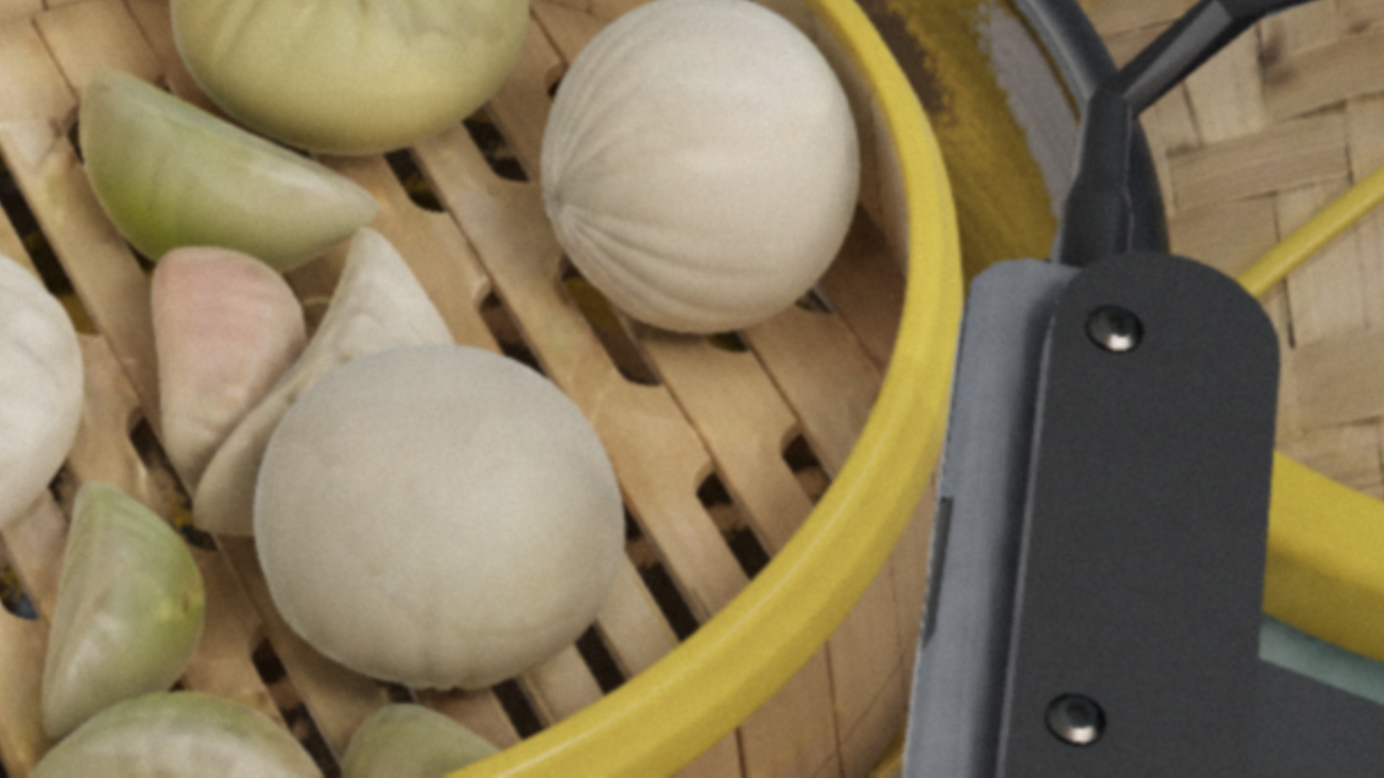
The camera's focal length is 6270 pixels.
Query: In this picture, how far from the camera is the smooth round bun located at (x=394, y=525)? No need to be exact.
Result: 85 cm from the camera.
Query: Estimate the camera's range to the white pleated bun located at (x=654, y=154). No need to be exact.
Result: Depth: 89 cm.
Query: Need depth of the pale green dumpling located at (x=277, y=206) from the camera. No need to be exact.
Result: About 92 cm from the camera.
Query: Give me the width of the white pleated bun located at (x=654, y=154), please. No need to be exact.
Result: I'd put it at 5 cm.
Query: Could you estimate how far the green dumpling located at (x=152, y=620) is from the camera? No need to be exact.
Result: Around 87 cm.
Query: Give me the width of the smooth round bun located at (x=394, y=525), please. No need to be exact.
Result: Just about 5 cm.
